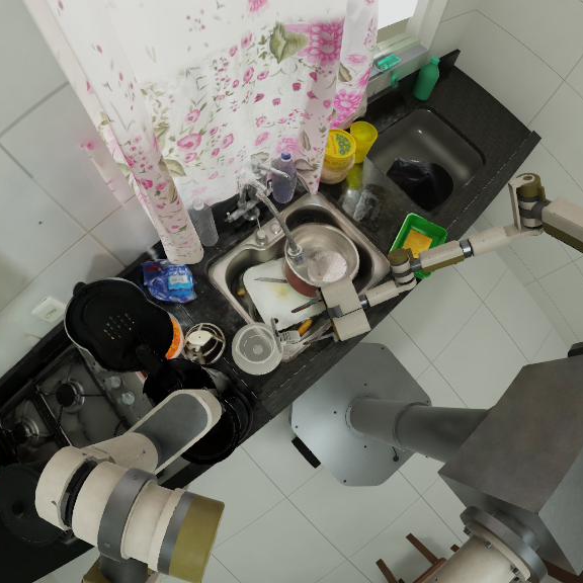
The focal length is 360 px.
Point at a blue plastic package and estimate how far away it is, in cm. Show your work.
Location: (176, 281)
Edges: (143, 281), (195, 281)
Apparent size = 195 − 143 = 52 px
Physical size ≈ 16.2 cm
Depth = focal length × physical size ÷ apparent size = 360 × 16.2 ÷ 52 = 112.2 cm
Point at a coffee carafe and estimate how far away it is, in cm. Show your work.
Location: (255, 357)
Edges: (242, 327), (280, 360)
Apparent size = √((280 − 242)² + (360 − 327)²) = 50 px
Physical size ≈ 14.1 cm
Depth = focal length × physical size ÷ apparent size = 360 × 14.1 ÷ 50 = 101.5 cm
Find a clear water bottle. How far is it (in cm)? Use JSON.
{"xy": [204, 230], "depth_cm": 102.7}
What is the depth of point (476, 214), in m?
1.116
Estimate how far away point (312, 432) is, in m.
1.476
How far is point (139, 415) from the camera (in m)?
0.378
